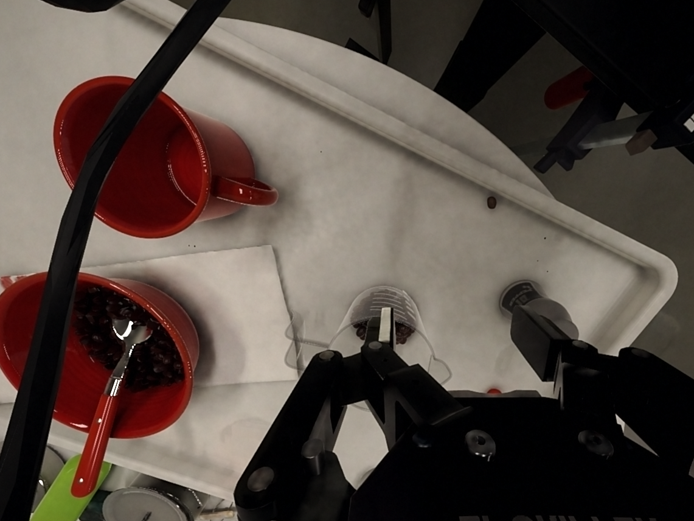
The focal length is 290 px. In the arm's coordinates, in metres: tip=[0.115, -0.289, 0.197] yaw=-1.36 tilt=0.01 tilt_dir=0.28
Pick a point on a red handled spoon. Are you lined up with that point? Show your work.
Red handled spoon: at (108, 406)
Spot straight below the gripper: (428, 264)
Gap right in the picture ≈ -0.292 m
Gap up in the picture ≈ -0.112 m
Picture right, in the arm's axes = (cos(yaw), sin(yaw)) = (cos(-1.36), sin(-1.36)) = (0.209, -0.978)
Picture up, in the arm's axes = (-sin(yaw), cos(yaw)) = (0.978, 0.209)
Move = gap right × picture right + gap up × picture up = -0.292 × (0.209, -0.978) + (-0.112) × (0.978, 0.209) = (-0.171, 0.262) m
Goal = tip + move = (0.115, -0.289) + (-0.171, 0.262) = (-0.056, -0.027) m
Distance to move = √((-0.171)² + 0.262²) = 0.313 m
Lined up (within 0.02 m)? 0.313 ≥ 0.02, so no
